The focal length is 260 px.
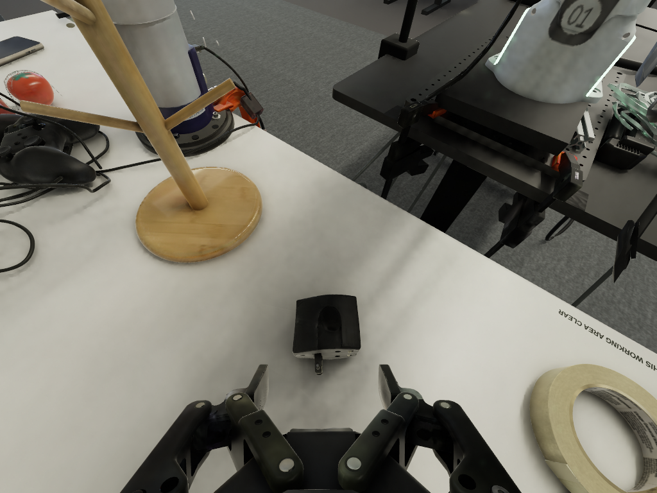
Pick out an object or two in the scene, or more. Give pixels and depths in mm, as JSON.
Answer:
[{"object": "smartphone", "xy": [11, 51], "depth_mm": 574}, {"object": "travel adapter", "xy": [318, 325], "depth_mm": 236}, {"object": "wooden holder", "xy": [218, 219], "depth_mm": 340}, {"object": "thin black cable", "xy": [46, 185], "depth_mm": 304}, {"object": "red toy tomato", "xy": [31, 88], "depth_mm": 445}]

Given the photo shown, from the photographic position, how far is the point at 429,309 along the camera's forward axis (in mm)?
299

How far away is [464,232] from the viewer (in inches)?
50.51

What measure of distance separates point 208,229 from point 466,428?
321 millimetres

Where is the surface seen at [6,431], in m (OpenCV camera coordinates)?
(-0.281, 0.162, 0.226)

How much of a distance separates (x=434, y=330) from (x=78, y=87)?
0.785m

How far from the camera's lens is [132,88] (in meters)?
0.217

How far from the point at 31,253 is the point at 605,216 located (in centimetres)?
73.7

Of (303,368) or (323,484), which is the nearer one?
(323,484)

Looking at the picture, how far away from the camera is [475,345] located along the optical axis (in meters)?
0.279

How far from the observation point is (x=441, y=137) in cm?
43.3

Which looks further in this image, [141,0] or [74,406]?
[141,0]

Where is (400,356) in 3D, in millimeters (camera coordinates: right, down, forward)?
(75, 115, 270)

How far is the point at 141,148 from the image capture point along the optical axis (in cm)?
43.1

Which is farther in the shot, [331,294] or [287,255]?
[287,255]

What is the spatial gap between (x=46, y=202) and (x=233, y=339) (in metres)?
0.348

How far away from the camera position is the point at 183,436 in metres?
0.114

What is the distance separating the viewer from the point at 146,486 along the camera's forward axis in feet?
0.301
